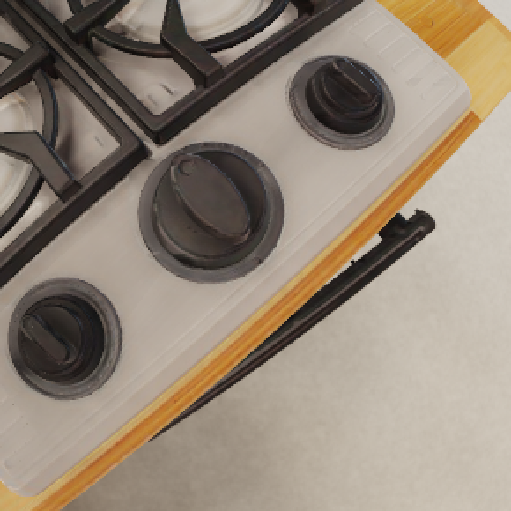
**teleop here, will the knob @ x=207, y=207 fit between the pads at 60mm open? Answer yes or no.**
yes

